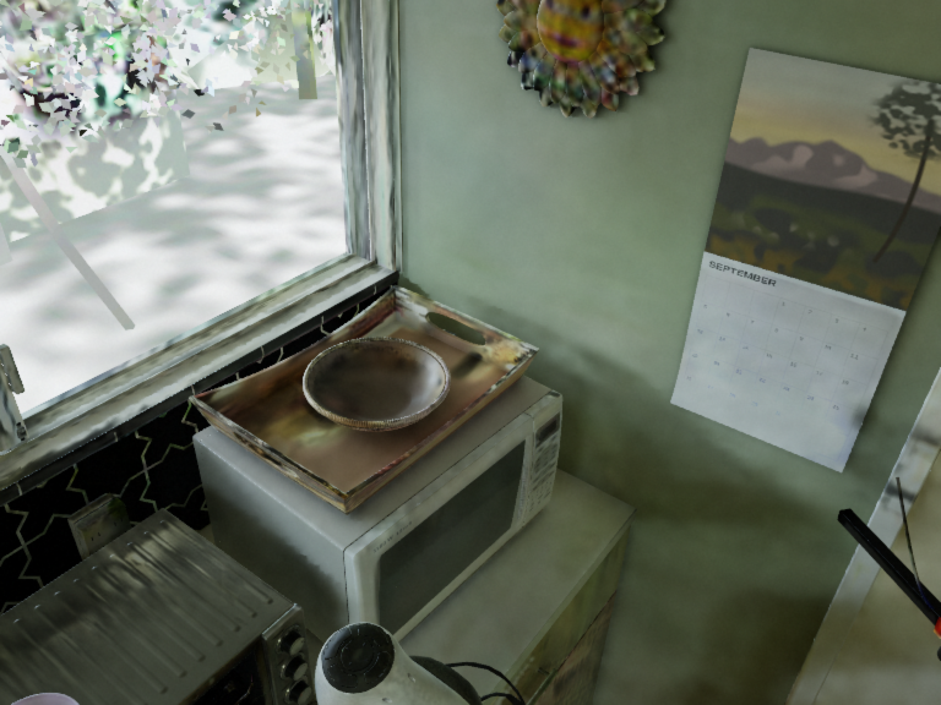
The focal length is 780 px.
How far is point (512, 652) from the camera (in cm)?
132.9
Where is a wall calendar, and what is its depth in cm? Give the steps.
Location: (754, 359)
Edges: (776, 445), (860, 68)
Size in pixels = sqrt((860 - 776)^2 + (445 - 68)^2) = 386 px
True size: about 60.1 cm
Depth = focal length * true size / size in pixels = 780 * 60.1 / 386 = 121.4 cm
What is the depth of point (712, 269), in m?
1.26
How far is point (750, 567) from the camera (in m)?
1.50
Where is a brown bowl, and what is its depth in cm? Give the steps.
Location: (346, 380)
Edges: (302, 384), (450, 384)
Size in pixels = 450 - 302 = 148 px
True size: about 24.9 cm
Depth = focal length * true size / size in pixels = 780 * 24.9 / 148 = 131.2 cm
